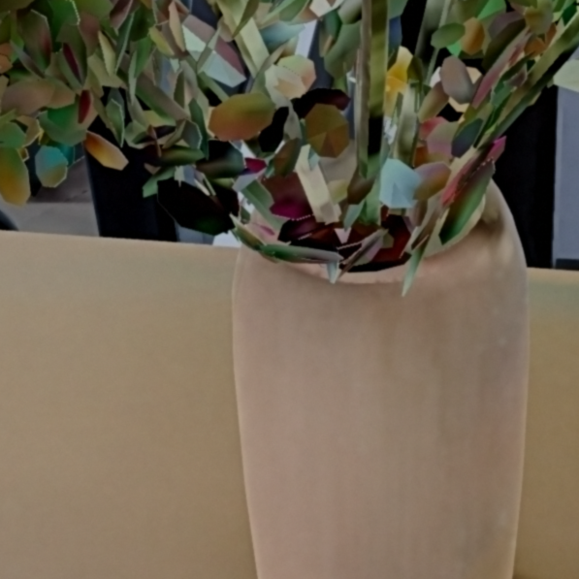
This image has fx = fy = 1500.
I'd like the distance from the camera to the surface at (353, 38).
[A] 16.3 in
[B] 9.6 in
Answer:
[B] 9.6 in
How far is the surface at (371, 118) from me, looking through this camera?
[A] 6.1 in
[B] 8.9 in
Answer:
[B] 8.9 in
How far from the surface at (505, 215) is the surface at (371, 118)?
[A] 3.7 in
[B] 2.3 in
Answer:
[B] 2.3 in
Depth-wise, how much farther is the surface at (486, 434) than the surface at (544, 18)?
[A] 2.3 in
[B] 1.4 in
Answer:
[A] 2.3 in
Guess how far the surface at (10, 147) is from the lens.
[A] 4.2 in
[B] 6.4 in
[C] 9.5 in
[D] 14.3 in
Answer:
[C] 9.5 in
How much is the distance from the surface at (10, 147) to the surface at (486, 434)?
[A] 2.4 in
[B] 0.9 in
[C] 4.1 in
[D] 1.5 in
Answer:
[C] 4.1 in
Please report the distance between the lens and the surface at (505, 215).
[A] 10.9 in
[B] 36.4 in
[C] 16.3 in
[D] 24.3 in
Answer:
[A] 10.9 in
